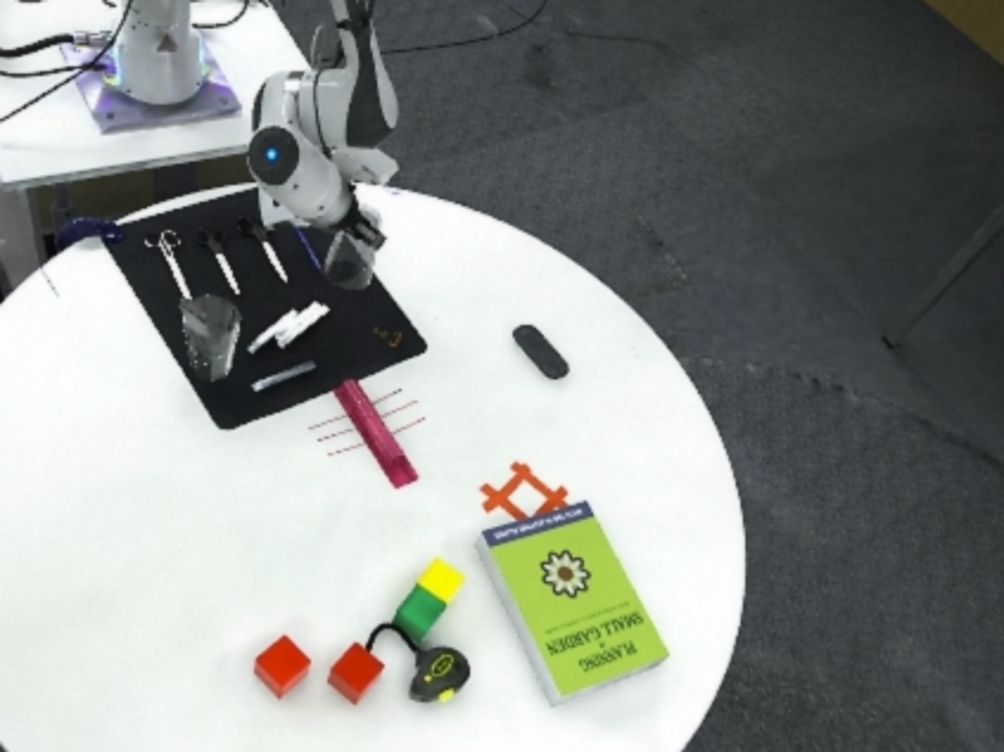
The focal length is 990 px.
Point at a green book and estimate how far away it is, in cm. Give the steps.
Position in the image: (566, 615)
Edge pixels: (531, 517), (611, 685)
Size in pixels = √((611 − 531)² + (685 − 517)²) = 186 px
Real size ≈ 25.9 cm
Depth = focal length × real size ÷ size in pixels = 990 × 25.9 ÷ 186 = 137.9 cm
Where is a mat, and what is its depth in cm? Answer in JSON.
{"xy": [352, 326], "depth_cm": 159.7}
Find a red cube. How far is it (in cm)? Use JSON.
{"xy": [357, 660], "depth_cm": 124.1}
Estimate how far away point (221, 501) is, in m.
1.374
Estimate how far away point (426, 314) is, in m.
1.651
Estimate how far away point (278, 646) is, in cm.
122.7
